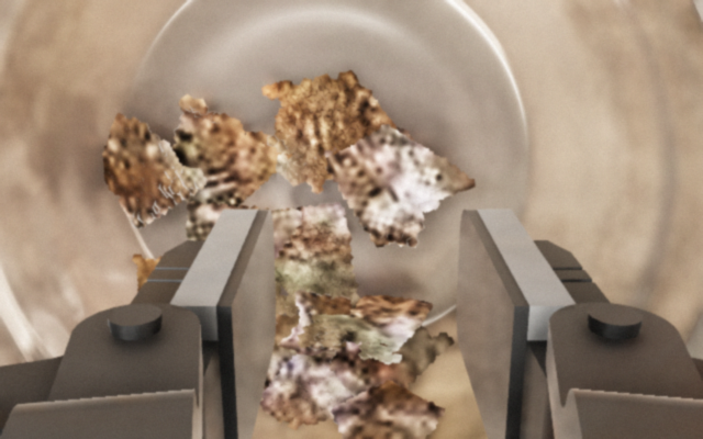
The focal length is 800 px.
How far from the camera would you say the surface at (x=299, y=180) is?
15.0 centimeters
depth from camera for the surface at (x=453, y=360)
15.8 centimeters
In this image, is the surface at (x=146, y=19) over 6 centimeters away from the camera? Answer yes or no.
yes
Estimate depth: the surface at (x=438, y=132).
15.2 centimeters
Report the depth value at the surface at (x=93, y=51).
13.7 centimeters
